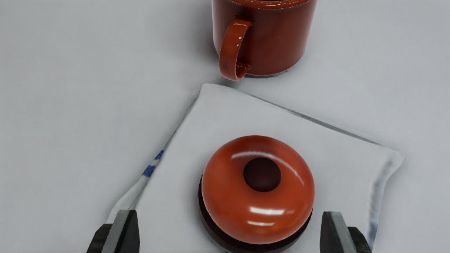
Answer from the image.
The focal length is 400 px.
Question: Figure out the distance from the fingertips to the spot at [370, 29]. Use inches. Reply in plain English.
Answer: The Euclidean distance from the gripper fingertips to the spot at [370, 29] is 10.1 inches.

Question: My fingers vs the orange-red dome at pixel [256, 214]: how far apart, left to right in inches? Reply in plain English.
Answer: The left/right displacement of the orange-red dome at pixel [256, 214] relative to the tool tip is 0.6 inches to the right.

Question: Is the gripper pointing at the spot at [200, 146] tightly enough, meaning within 0.4 inches? Write 1 for yes and 0 for no.
Answer: 0

Question: Please check if the fingers are aligned to the spot at [97, 216] within 1.8 inches. Write 1 for yes and 0 for no.
Answer: 0

Question: After going 3 inches forward, am I still short of the spot at [200, 146]? Write 1 for yes and 0 for no.
Answer: 1

